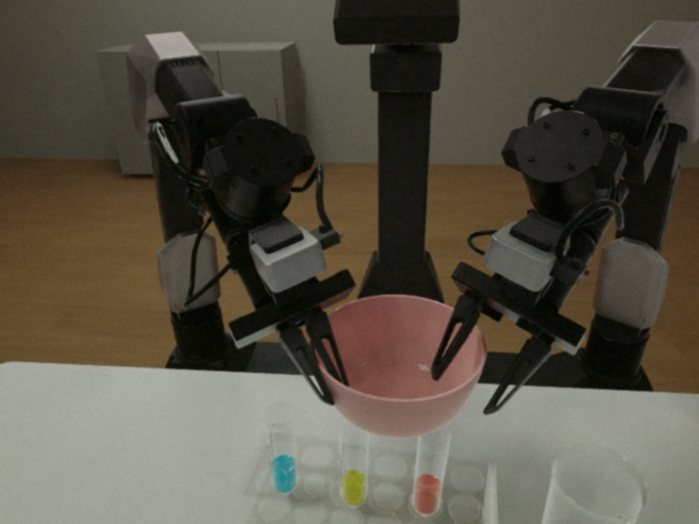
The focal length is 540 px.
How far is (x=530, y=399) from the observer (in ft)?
2.325

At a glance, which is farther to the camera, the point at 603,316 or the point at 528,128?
the point at 603,316

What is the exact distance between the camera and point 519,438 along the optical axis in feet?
2.133

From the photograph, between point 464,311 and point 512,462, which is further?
point 512,462

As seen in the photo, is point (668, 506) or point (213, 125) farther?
point (668, 506)

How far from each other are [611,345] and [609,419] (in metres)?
0.152

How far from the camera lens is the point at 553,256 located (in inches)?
13.39

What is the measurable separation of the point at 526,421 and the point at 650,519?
0.538 ft

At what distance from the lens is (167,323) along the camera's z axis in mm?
2170

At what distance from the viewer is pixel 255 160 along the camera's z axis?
377 mm

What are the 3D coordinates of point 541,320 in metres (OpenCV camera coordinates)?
(0.142, 0.043, 0.398)

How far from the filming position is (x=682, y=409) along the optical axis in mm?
687

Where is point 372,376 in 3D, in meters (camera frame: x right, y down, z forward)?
(0.022, 0.111, 0.521)

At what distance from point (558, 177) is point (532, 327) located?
11.5 cm

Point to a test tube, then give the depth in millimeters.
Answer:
[281, 442], 523 millimeters

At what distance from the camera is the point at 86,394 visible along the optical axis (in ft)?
2.413

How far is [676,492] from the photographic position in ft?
1.894

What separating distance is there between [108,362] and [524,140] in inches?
75.50
